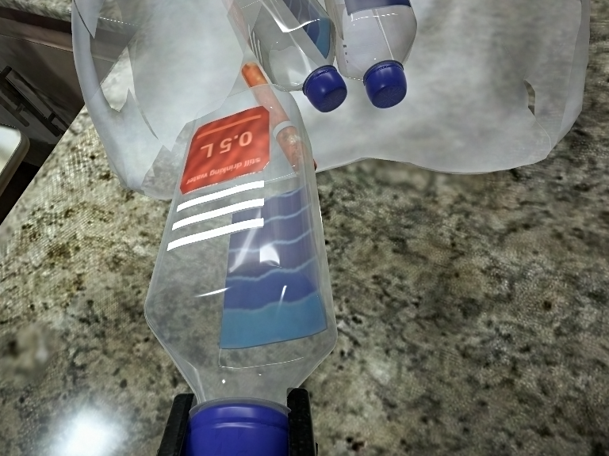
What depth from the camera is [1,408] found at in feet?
0.82

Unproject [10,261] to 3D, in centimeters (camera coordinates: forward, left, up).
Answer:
(29.2, 24.2, -2.8)

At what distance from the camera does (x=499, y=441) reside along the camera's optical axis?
0.786 ft

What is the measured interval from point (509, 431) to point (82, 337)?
29.1cm

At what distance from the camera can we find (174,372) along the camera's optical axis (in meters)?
0.26

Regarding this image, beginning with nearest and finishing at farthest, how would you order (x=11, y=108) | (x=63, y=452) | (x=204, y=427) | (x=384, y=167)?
(x=204, y=427)
(x=63, y=452)
(x=384, y=167)
(x=11, y=108)

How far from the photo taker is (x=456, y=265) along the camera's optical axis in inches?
11.14

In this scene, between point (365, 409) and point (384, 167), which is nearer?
point (365, 409)

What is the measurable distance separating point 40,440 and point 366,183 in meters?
0.30

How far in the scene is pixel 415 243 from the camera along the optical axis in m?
0.29

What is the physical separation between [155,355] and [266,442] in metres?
0.19

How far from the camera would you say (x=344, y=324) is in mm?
268

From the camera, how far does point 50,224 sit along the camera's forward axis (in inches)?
11.99

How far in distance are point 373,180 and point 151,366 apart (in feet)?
0.72

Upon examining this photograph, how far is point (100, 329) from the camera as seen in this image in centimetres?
26.9

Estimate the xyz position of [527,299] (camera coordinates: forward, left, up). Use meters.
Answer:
(0.273, -0.150, -0.049)

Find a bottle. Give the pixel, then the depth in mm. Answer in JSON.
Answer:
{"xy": [224, 226], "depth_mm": 129}

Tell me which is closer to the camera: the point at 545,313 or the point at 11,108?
the point at 545,313
